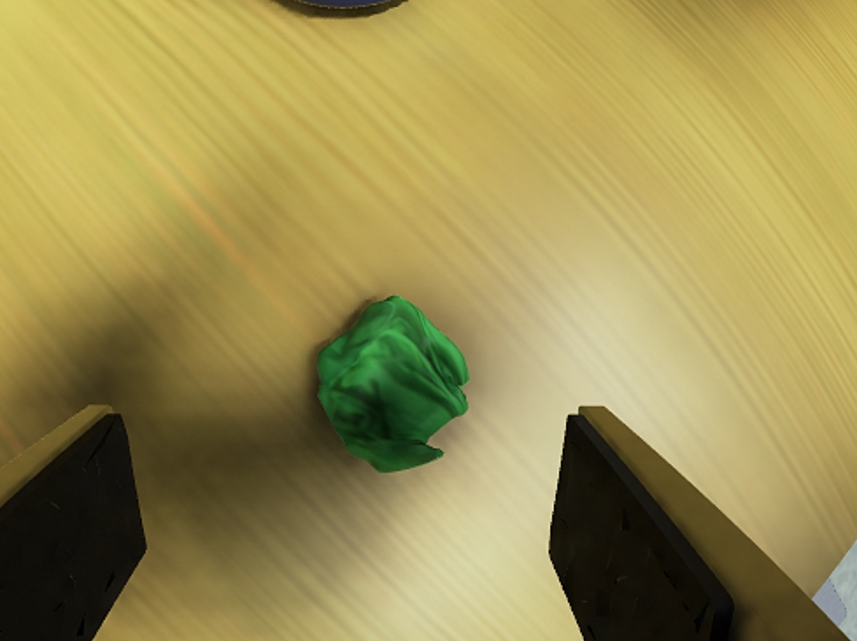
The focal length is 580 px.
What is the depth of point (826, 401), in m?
0.167
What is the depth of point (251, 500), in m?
0.162
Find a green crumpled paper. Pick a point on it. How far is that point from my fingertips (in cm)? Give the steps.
Where the fingertips would meet: pixel (339, 489), depth ~ 8.3 cm
Green crumpled paper: pixel (395, 368), depth ~ 14.2 cm
Forward = object depth - fingertip depth = 14.2 - 8.3 = 5.9 cm
Right of the fingertips ~ 0.9 cm
Down from the fingertips ~ -2.1 cm
Straight-line distance = sqrt(forward**2 + right**2 + down**2) = sqrt(5.9**2 + 0.9**2 + (-2.1)**2) = 6.3 cm
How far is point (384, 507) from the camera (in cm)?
16.3
